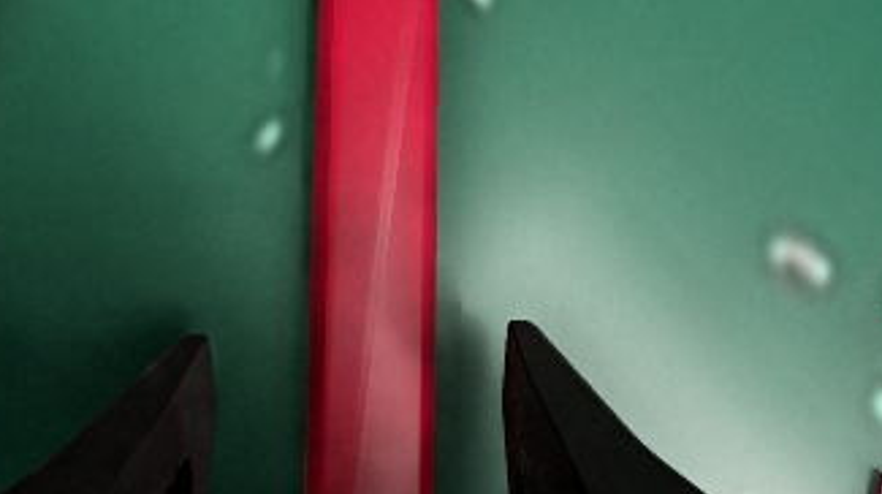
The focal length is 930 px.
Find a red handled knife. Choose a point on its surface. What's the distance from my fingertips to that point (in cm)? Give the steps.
Where the fingertips would meet: pixel (357, 367), depth ≈ 11.8 cm
Red handled knife: pixel (348, 386), depth ≈ 12.0 cm
Forward = object depth - fingertip depth = 12.0 - 11.8 = 0.2 cm
Right of the fingertips ≈ -0.1 cm
Down from the fingertips ≈ 0.3 cm
Total distance = √(forward² + right² + down²) = √(0.2² + (-0.1)² + 0.3²) = 0.4 cm
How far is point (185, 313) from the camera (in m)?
0.131
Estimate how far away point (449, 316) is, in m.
0.131
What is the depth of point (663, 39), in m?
0.140
